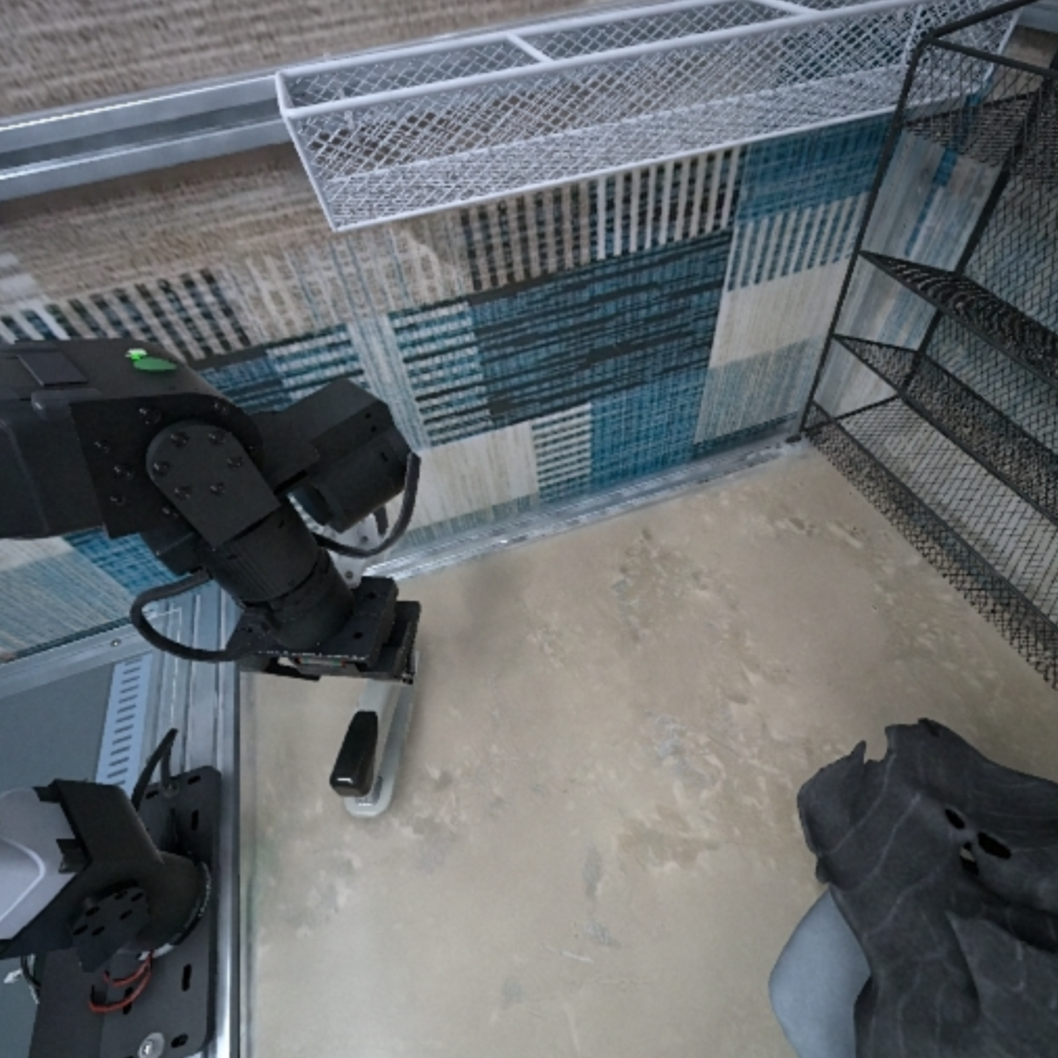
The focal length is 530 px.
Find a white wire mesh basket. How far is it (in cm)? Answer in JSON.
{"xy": [334, 107], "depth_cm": 25.0}
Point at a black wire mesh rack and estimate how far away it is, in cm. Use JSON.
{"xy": [1048, 86], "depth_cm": 34.7}
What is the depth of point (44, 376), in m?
0.192
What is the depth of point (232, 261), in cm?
38.3
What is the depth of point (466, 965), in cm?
37.8
